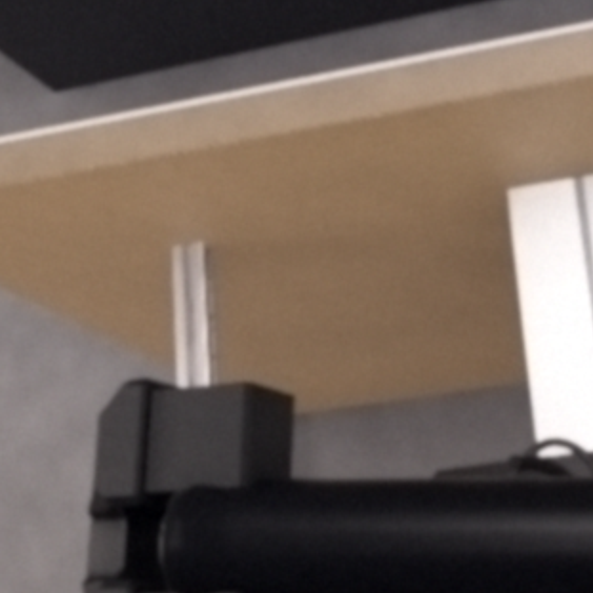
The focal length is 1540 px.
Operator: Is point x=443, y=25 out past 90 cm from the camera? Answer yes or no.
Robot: yes
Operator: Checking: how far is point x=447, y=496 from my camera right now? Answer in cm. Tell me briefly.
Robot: In camera coordinates, point x=447, y=496 has a depth of 47.2 cm.
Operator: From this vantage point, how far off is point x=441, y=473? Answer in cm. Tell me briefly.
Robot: From where the picture was taken, point x=441, y=473 is about 85.5 cm away.
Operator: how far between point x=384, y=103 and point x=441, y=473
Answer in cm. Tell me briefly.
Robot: Going straight from point x=384, y=103 to point x=441, y=473 covers 21.5 cm.
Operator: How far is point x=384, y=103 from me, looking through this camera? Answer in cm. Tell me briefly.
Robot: Looking through the camera, point x=384, y=103 is about 77.3 cm away.
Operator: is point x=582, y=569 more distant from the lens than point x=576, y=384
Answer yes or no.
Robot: no
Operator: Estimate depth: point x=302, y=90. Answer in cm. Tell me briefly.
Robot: Point x=302, y=90 sits 79.1 cm from the camera.
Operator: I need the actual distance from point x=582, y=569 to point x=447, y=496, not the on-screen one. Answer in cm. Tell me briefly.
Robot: In the real scene, point x=582, y=569 and point x=447, y=496 are separated by 4.7 cm, point to point.
